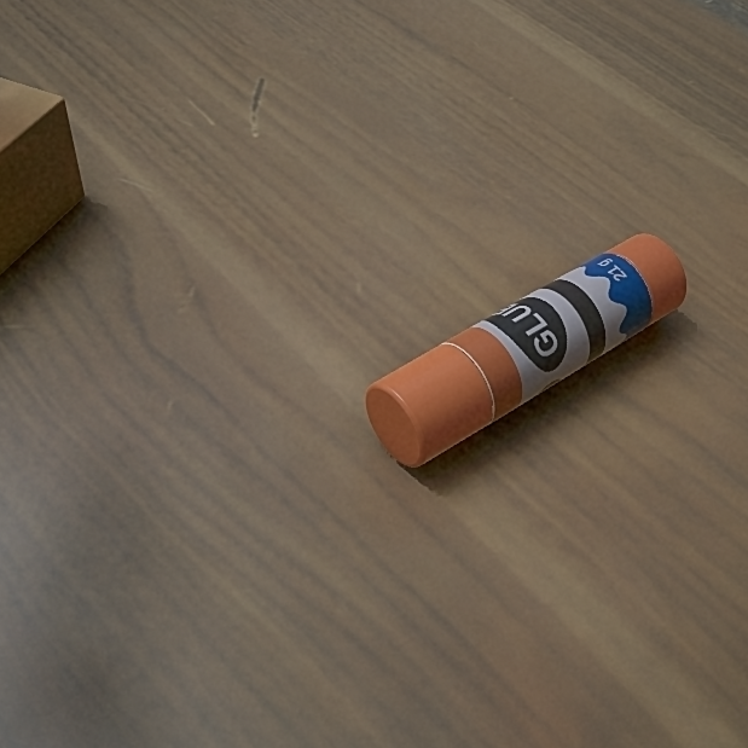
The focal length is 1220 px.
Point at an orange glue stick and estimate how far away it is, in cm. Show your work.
Pixel: (587, 325)
Opposite edges: (549, 282), (594, 360)
Size in the image = sqrt((594 - 549)^2 + (360 - 282)^2) = 90 px
Actual size: about 2.6 cm
Distance = focal length * actual size / size in the image = 1220 * 2.6 / 90 = 35.2 cm
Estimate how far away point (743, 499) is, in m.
0.33
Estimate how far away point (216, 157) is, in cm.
43.2
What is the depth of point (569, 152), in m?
0.44
